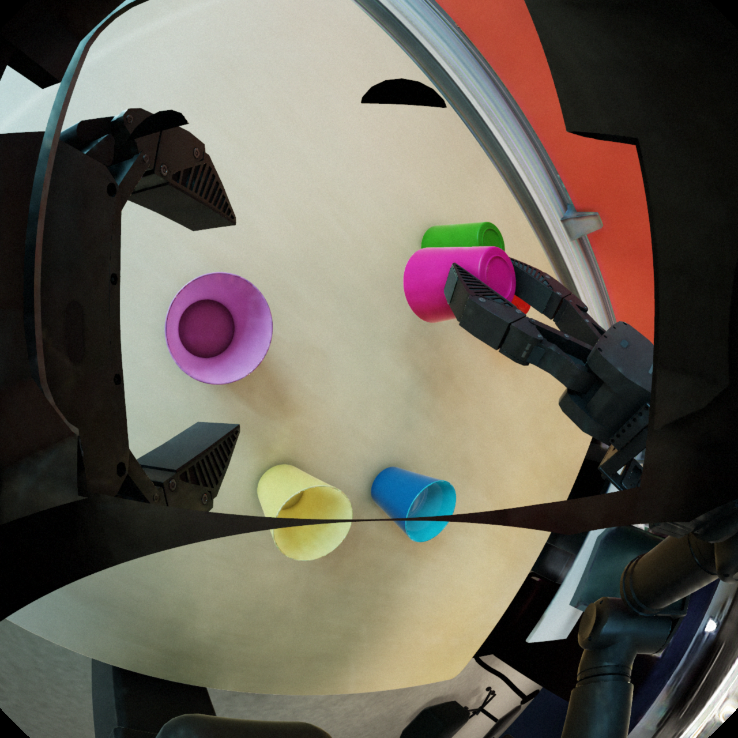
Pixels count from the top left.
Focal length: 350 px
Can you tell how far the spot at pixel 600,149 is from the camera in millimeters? 376
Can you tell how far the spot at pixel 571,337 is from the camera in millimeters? 213
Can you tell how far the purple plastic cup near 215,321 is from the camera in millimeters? 287
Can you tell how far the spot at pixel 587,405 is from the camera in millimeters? 201
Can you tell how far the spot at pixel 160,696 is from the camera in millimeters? 244
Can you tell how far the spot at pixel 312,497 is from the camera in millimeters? 341
